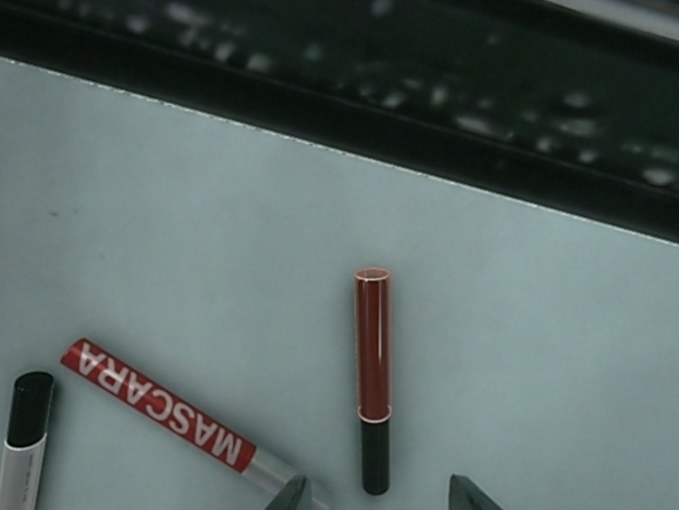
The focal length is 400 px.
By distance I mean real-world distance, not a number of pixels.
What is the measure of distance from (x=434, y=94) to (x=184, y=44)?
0.318 feet

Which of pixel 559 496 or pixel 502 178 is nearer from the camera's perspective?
pixel 502 178

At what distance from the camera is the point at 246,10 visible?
14.7cm

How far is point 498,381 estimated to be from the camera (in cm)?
18.2

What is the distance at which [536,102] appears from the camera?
0.483 ft

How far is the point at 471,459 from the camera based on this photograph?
0.637 ft

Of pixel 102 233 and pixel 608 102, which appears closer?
pixel 608 102

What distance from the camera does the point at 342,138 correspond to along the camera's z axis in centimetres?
17.6

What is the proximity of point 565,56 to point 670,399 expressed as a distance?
16.0cm

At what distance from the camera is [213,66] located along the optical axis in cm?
17.1

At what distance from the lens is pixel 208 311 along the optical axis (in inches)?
7.18

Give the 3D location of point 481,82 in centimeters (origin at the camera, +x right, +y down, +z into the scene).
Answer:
(5.6, -6.6, 14.7)

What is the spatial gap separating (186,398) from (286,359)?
0.169ft

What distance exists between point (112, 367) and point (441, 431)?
0.15 meters

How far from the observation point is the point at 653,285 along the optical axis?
164 millimetres

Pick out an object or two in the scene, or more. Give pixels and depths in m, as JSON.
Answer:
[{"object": "red cylinder", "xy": [146, 395], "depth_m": 0.183}, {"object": "dark red lip gloss tube", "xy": [374, 372], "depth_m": 0.167}]

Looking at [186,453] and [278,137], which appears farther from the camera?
[186,453]

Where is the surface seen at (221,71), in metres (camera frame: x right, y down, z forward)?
(-0.049, -0.080, 0.172)
